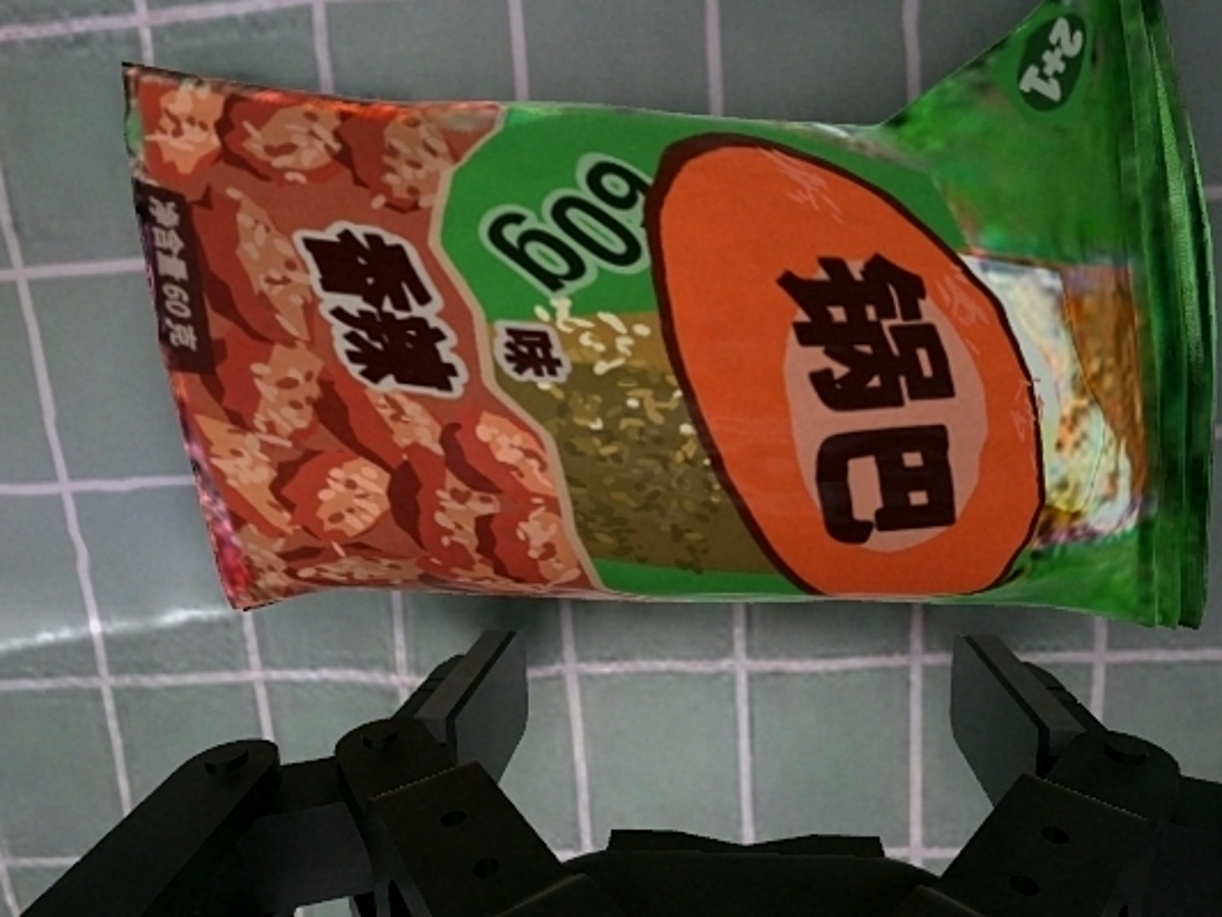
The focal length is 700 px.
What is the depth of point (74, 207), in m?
0.15
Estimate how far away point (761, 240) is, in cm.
10.2
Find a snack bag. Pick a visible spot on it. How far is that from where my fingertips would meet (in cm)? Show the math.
Where the fingertips would meet: pixel (734, 664), depth ≈ 14.7 cm
Snack bag: pixel (1032, 332), depth ≈ 10.5 cm
Forward = object depth - fingertip depth = 10.5 - 14.7 = -4.2 cm
Right of the fingertips ≈ 4.1 cm
Down from the fingertips ≈ -6.2 cm
Distance = sqrt(forward^2 + right^2 + down^2) = sqrt((-4.2)^2 + 4.1^2 + (-6.2)^2) = 8.5 cm
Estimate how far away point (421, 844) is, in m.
0.07
